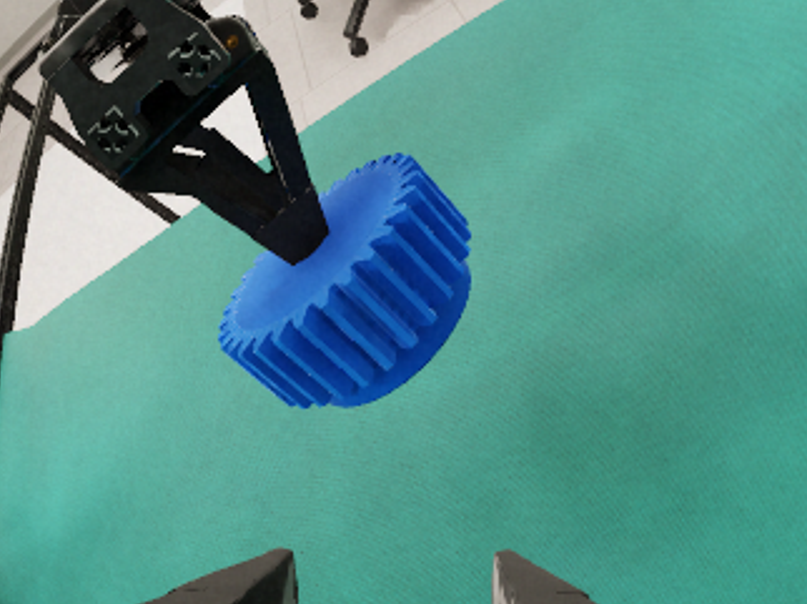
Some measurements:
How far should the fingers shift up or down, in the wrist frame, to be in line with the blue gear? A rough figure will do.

Up: 0.06 m.

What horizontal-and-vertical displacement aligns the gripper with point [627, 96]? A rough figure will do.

Right: 0.11 m / up: 0.15 m.

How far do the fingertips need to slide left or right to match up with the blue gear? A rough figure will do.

Left: 0.01 m.

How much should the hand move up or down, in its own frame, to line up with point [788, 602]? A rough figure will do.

Down: 0.07 m.

